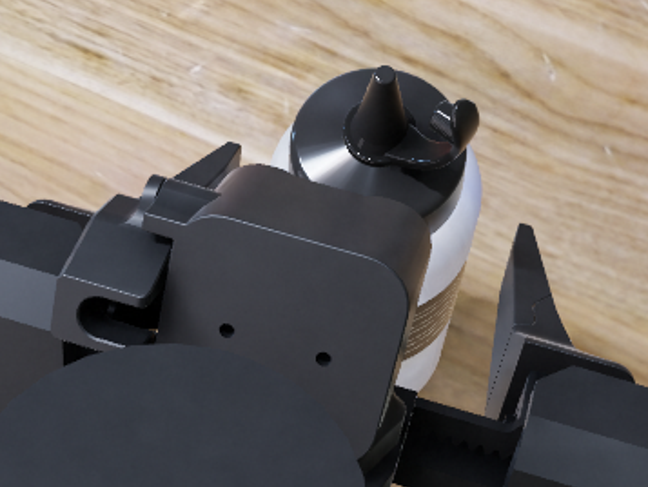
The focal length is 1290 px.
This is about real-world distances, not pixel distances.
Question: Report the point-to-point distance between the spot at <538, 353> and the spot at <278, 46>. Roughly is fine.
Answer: about 26 centimetres

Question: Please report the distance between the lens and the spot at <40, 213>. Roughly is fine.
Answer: about 32 centimetres

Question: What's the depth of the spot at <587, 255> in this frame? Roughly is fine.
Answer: about 50 centimetres

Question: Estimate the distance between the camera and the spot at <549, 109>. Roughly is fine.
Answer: about 53 centimetres

